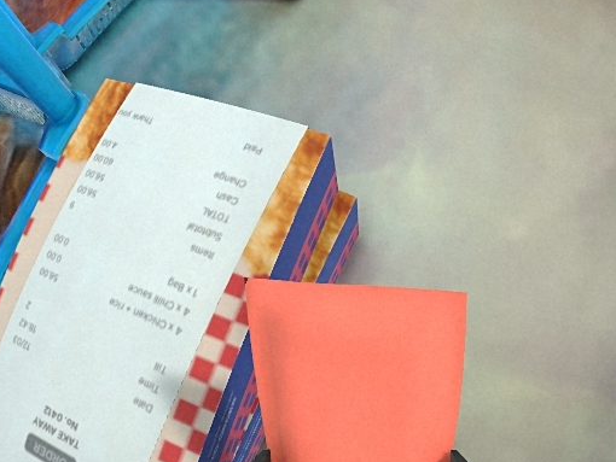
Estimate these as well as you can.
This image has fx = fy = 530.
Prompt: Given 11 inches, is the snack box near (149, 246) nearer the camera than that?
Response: Yes.

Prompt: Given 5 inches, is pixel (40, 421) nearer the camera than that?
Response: No.

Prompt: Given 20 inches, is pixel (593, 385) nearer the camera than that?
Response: Yes.

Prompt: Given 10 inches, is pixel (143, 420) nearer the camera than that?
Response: Yes.

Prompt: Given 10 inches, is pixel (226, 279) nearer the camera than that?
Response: Yes.

